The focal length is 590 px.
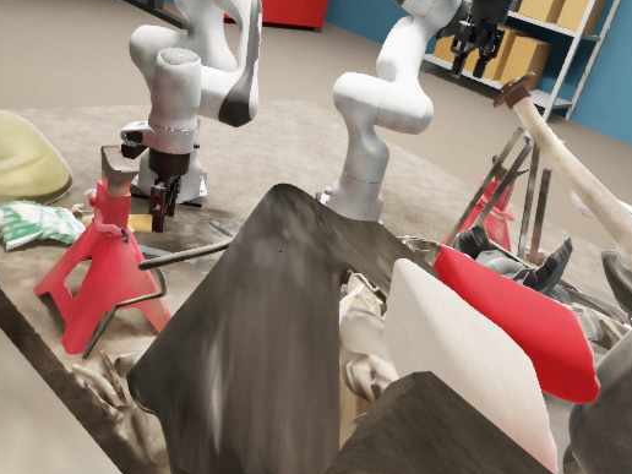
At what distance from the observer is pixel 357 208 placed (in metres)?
1.541

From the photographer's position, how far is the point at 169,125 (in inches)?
43.44

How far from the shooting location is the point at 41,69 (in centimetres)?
217.7

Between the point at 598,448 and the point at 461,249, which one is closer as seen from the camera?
the point at 598,448

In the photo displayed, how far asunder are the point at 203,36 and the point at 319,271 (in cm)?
77.9

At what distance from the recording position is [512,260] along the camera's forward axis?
3.368 feet

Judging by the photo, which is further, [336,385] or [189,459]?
[189,459]

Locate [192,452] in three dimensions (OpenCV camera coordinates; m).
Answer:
(-0.151, 0.267, 0.736)

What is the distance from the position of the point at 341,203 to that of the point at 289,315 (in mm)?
837

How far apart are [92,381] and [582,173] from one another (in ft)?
2.550

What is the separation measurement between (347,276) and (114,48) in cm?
187.9

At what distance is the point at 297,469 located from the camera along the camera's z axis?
0.647 m

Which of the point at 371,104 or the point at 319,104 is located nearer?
the point at 371,104

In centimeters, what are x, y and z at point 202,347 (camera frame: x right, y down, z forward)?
(-14.6, 14.4, 77.4)

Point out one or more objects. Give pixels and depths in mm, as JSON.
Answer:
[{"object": "red elongated casing", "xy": [501, 301], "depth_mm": 497}, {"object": "grey sheet", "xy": [216, 359], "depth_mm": 753}, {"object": "red jack stand", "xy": [119, 281], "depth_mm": 994}, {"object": "bent metal tube", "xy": [206, 251], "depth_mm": 809}]

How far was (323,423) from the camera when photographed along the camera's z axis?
2.190ft

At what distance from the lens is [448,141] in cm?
260.5

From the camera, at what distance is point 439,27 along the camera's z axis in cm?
153.9
